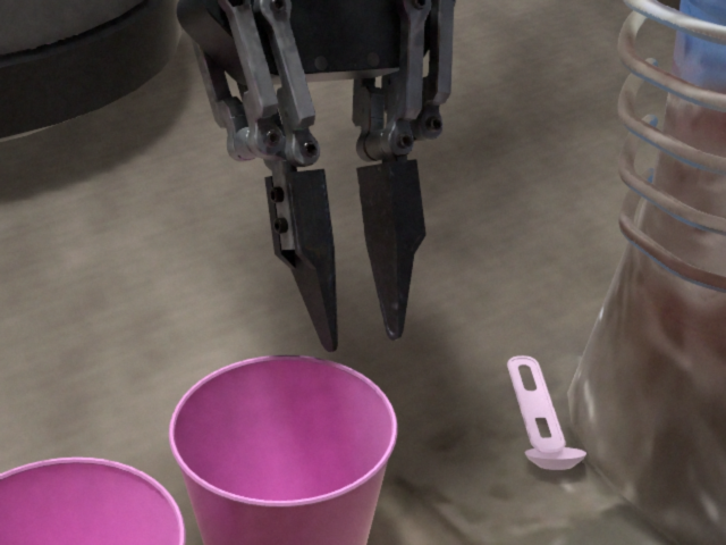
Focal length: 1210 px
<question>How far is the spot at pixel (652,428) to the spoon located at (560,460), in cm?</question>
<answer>4.2 centimeters</answer>
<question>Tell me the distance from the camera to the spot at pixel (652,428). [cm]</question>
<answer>47.0 centimeters</answer>
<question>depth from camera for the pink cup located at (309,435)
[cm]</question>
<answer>46.7 centimeters</answer>
